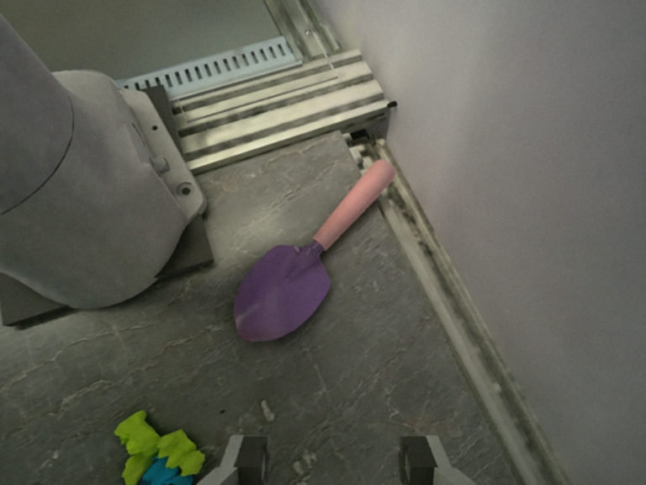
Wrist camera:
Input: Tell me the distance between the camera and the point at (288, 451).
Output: 27.4 centimeters
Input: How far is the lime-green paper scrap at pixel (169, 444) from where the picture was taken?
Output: 25.4 centimeters
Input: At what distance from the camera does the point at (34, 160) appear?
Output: 16.6 centimeters
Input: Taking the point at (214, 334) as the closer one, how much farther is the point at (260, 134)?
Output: 7.8 centimeters
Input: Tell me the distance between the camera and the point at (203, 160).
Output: 35.4 centimeters
